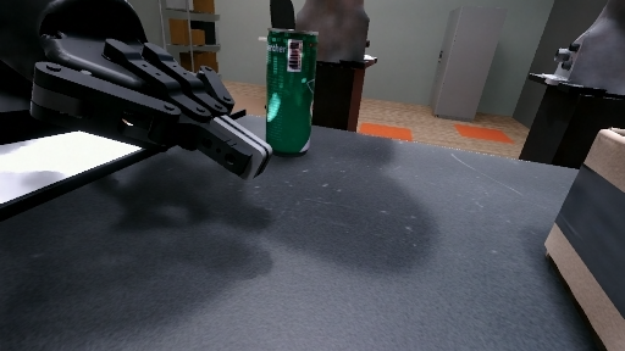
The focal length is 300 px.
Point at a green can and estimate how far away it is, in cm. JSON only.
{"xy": [296, 107], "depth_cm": 32.0}
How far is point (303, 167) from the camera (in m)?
0.326
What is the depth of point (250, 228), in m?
0.221
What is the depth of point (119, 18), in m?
0.189
